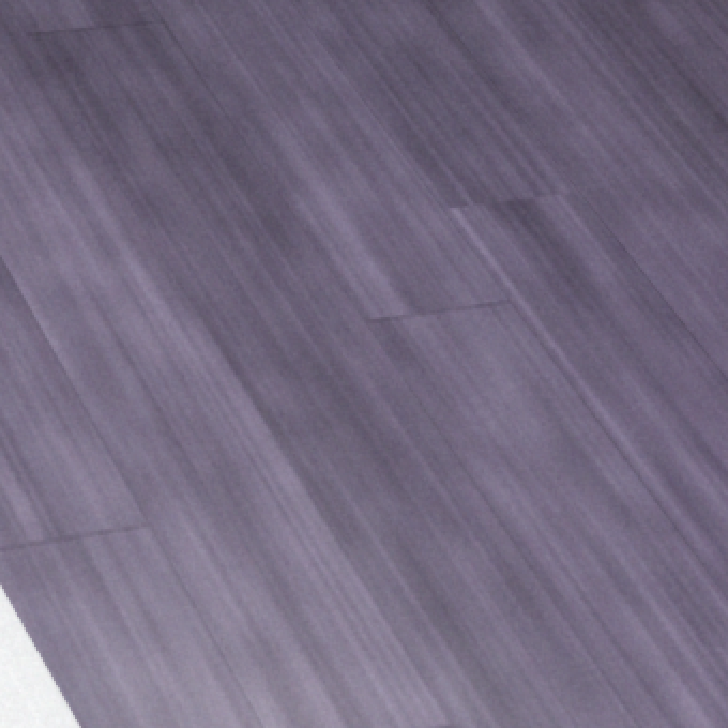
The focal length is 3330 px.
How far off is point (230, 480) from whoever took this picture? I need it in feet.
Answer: 12.0 feet
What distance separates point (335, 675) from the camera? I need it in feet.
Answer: 11.2 feet
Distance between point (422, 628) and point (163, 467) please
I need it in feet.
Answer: 1.2 feet
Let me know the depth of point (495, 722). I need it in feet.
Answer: 11.2 feet
